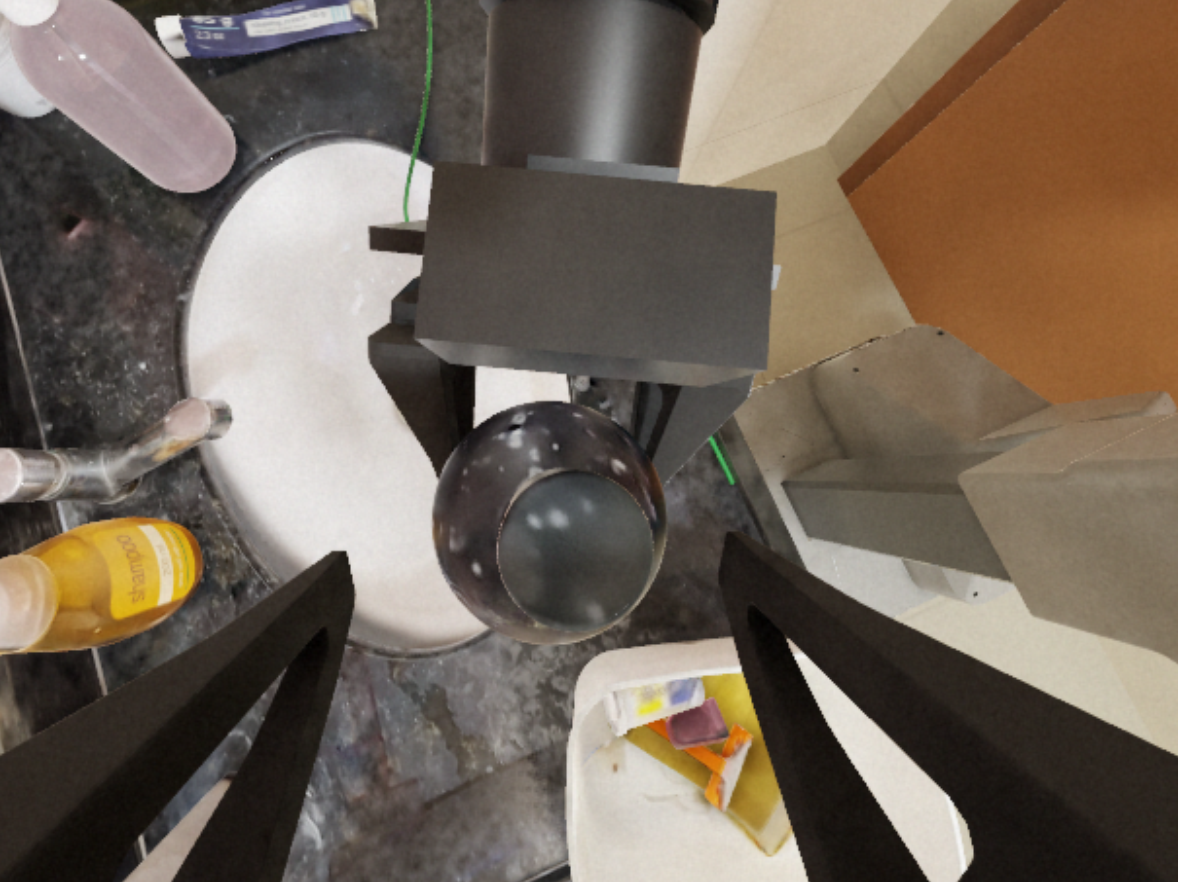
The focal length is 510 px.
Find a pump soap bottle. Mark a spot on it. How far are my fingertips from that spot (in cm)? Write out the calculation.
Where the fingertips would meet: pixel (538, 566), depth ≈ 11.2 cm
Pump soap bottle: pixel (104, 41), depth ≈ 29.8 cm
Forward = object depth − fingertip depth = 29.8 − 11.2 = 18.6 cm
Right of the fingertips ≈ -25.6 cm
Down from the fingertips ≈ -23.9 cm
Straight-line distance = √(forward² + right² + down²) = √(18.6² + (-25.6)² + (-23.9)²) = 39.7 cm
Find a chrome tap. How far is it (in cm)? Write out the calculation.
Location: (205, 421)
Edges: (58, 484), (233, 420)
Size in the image = √((233 − 58)² + (484 − 420)²) = 186 px
Real size ≈ 11.3 cm
Distance from the camera = focal length × real size ÷ size in the image = 510 × 11.3 ÷ 186 = 31.0 cm
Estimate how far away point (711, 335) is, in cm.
6.1
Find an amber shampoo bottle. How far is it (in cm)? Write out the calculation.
Location: (96, 604)
Edges: (103, 521), (113, 642)
Size in the image = √((113 − 103)² + (642 − 521)²) = 121 px
Real size ≈ 6.8 cm
Distance from the camera = focal length × real size ÷ size in the image = 510 × 6.8 ÷ 121 = 28.7 cm
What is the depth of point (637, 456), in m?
0.124
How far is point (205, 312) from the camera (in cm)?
41.8
